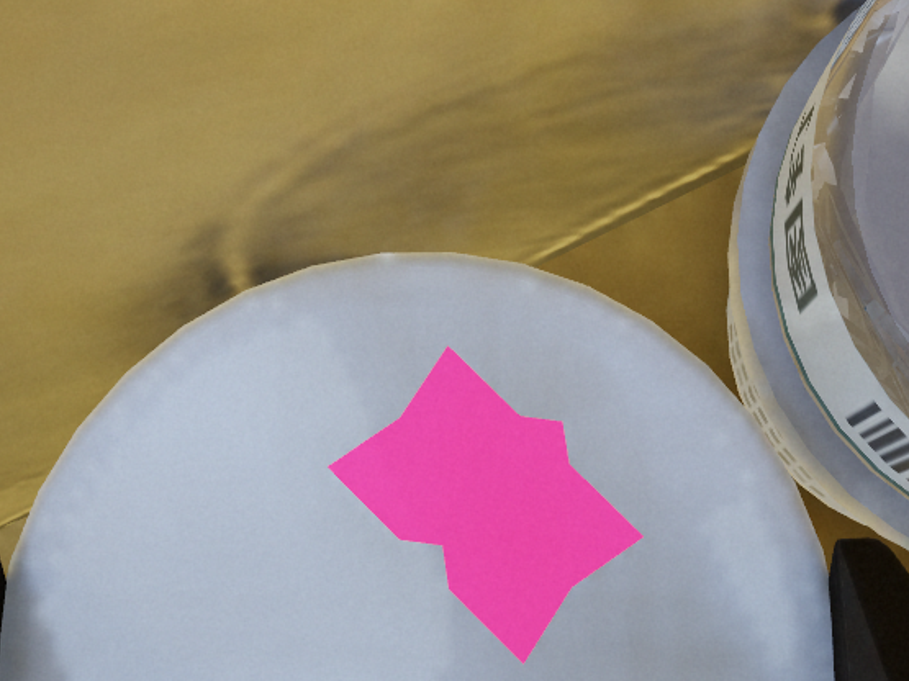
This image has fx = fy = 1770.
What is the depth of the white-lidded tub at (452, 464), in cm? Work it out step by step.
Real size ~ 1.7 cm
Edges: (407, 407), (580, 580)
Size in the image = sqrt((580 - 407)**2 + (580 - 407)**2) = 245 px
Distance from the camera = focal length * real size / size in the image = 1770 * 1.7 / 245 = 12.3 cm
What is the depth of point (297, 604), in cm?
12.0
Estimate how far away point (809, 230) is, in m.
0.136
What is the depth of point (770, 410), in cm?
16.0
